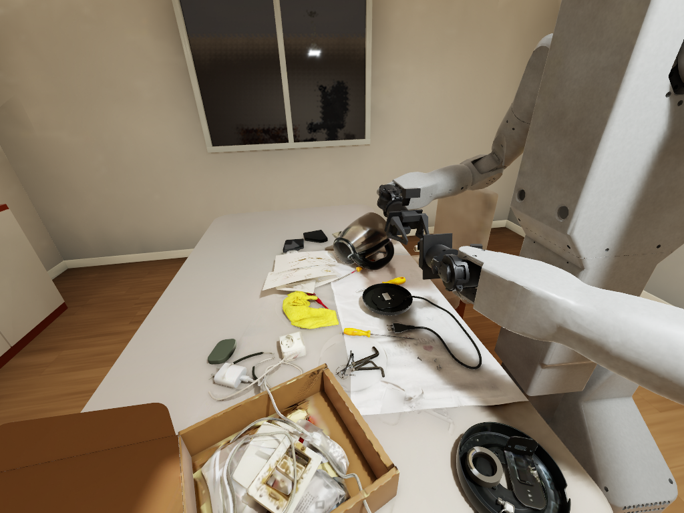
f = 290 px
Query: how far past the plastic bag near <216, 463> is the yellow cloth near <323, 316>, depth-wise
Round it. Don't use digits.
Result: thirty-three centimetres
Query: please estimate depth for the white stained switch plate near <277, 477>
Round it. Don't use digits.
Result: forty-four centimetres
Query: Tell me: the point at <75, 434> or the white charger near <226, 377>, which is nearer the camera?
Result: the point at <75, 434>
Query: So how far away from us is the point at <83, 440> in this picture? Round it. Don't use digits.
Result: forty-one centimetres
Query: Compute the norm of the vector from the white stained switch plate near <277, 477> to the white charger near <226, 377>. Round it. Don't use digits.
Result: twenty-four centimetres
